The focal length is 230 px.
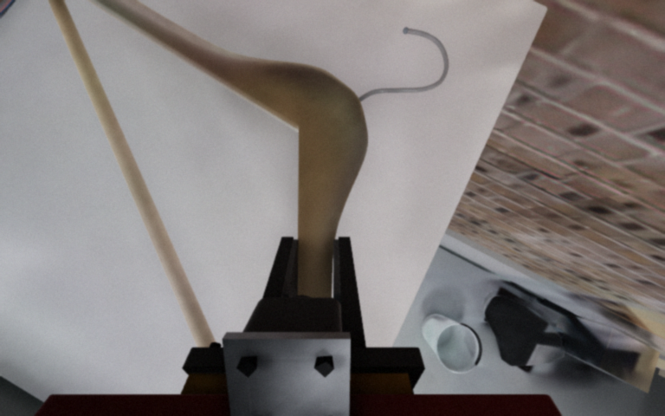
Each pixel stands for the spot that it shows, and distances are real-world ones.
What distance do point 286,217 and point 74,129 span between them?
0.658ft

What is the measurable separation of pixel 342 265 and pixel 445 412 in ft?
0.21

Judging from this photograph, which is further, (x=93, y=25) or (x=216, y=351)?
(x=93, y=25)

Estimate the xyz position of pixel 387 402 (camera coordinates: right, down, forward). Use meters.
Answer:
(0.016, 0.056, 0.066)

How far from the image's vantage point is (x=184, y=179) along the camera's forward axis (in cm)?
19.7

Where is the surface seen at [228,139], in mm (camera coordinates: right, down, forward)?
(-92, -61, 203)

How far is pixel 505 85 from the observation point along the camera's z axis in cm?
21.5

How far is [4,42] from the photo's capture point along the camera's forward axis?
0.21 m

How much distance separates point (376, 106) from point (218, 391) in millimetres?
217

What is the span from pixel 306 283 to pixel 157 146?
7.19 inches

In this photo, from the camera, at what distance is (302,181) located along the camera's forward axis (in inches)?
5.48

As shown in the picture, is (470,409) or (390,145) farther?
(390,145)

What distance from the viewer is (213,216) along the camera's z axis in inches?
7.62

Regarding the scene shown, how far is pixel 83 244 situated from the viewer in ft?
0.62

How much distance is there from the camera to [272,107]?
0.481 feet

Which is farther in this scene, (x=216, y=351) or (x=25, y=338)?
(x=25, y=338)

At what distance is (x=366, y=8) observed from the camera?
0.22m
